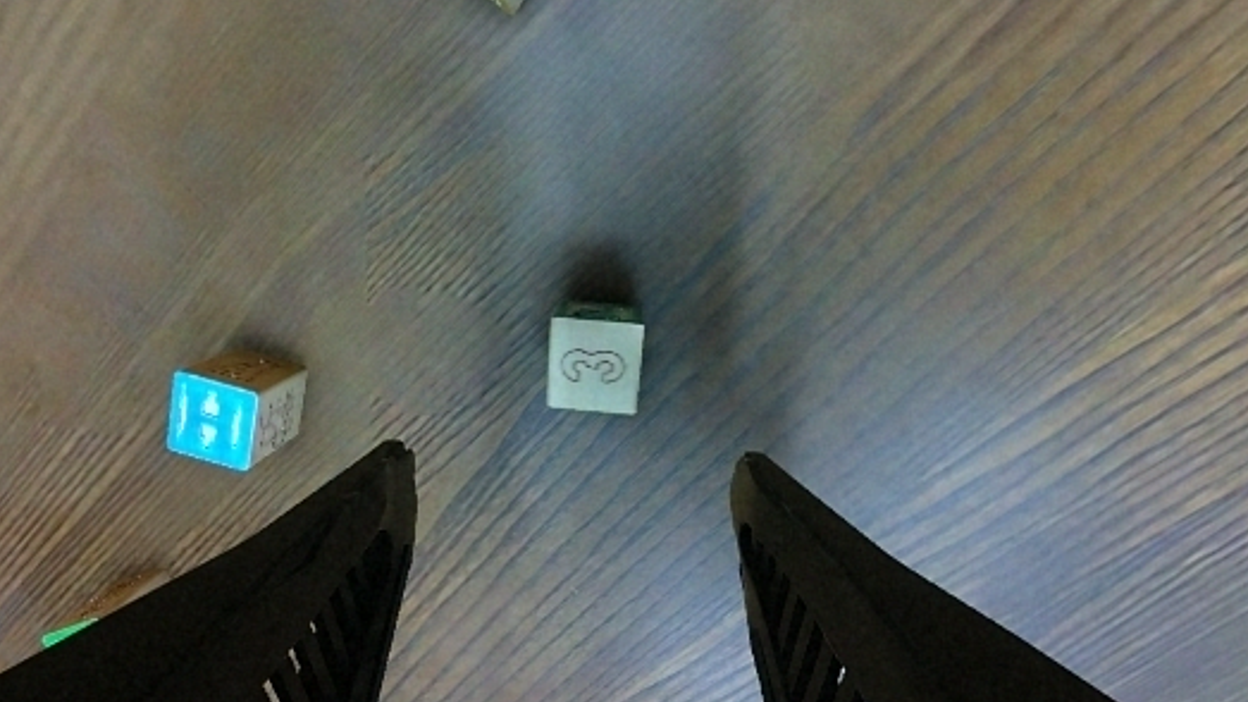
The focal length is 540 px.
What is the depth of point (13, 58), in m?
0.198
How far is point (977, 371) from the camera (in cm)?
19.0
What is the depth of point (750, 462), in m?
0.085
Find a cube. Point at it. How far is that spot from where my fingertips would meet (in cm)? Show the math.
Where the fingertips would meet: pixel (571, 475), depth ≈ 9.9 cm
Cube: pixel (600, 335), depth ≈ 16.8 cm
Ahead = object depth − fingertip depth = 16.8 − 9.9 = 6.9 cm
Right of the fingertips ≈ 0.8 cm
Down from the fingertips ≈ -2.2 cm
Distance = √(ahead² + right² + down²) = √(6.9² + 0.8² + (-2.2)²) = 7.3 cm
